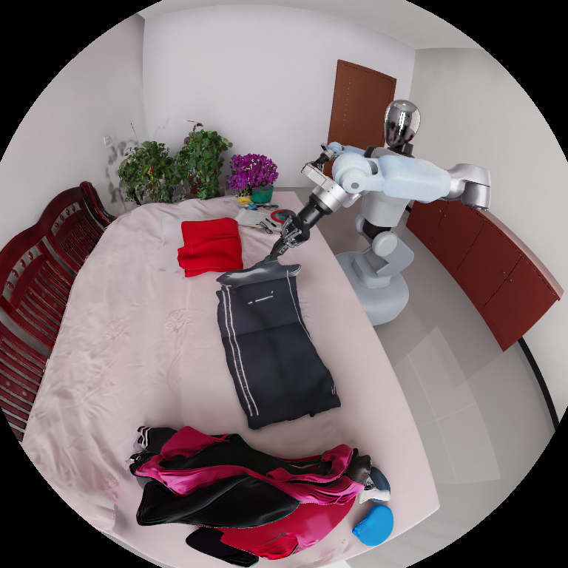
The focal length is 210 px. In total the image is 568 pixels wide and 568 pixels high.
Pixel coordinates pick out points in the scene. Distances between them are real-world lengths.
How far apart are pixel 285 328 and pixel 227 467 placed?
47.3cm

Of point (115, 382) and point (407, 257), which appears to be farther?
point (407, 257)

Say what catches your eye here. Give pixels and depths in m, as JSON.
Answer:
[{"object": "folded red garment", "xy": [220, 235], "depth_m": 0.964}, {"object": "green leafy plant", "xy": [162, 168], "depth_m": 1.209}, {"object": "folded dark garment", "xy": [286, 391], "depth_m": 0.562}, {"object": "bushy green houseplant", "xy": [200, 151], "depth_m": 1.236}]

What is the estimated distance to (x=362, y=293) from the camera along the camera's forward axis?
1.195 metres

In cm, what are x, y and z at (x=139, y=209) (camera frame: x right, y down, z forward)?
(-103.5, -53.2, 121.5)

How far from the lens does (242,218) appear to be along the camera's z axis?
1224 mm

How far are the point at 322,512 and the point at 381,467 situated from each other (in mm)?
215

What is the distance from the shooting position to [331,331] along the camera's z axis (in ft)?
2.378

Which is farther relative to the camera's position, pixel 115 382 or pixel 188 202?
pixel 188 202

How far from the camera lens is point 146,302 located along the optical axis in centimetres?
77.8

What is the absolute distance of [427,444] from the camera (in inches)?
30.35

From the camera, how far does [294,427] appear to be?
493 mm

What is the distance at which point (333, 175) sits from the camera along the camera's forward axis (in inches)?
17.05

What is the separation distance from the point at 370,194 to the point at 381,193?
0.078m

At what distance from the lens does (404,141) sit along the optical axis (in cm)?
66.8

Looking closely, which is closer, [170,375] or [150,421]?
[150,421]

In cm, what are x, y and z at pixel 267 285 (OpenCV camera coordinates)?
(-5.6, 0.4, 71.0)

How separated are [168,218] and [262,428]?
1.251 metres
